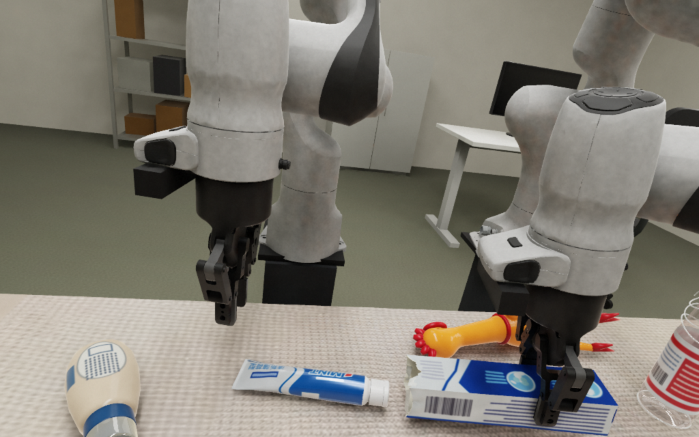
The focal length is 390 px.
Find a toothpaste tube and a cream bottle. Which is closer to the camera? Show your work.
Toothpaste tube: pixel (255, 375), depth ~ 47.6 cm
Cream bottle: pixel (97, 364), depth ~ 41.8 cm
Comparison: 41.8 < 47.6
Closer to the camera: cream bottle
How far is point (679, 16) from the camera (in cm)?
41.1
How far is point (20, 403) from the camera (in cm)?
41.5
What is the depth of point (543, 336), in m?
0.410
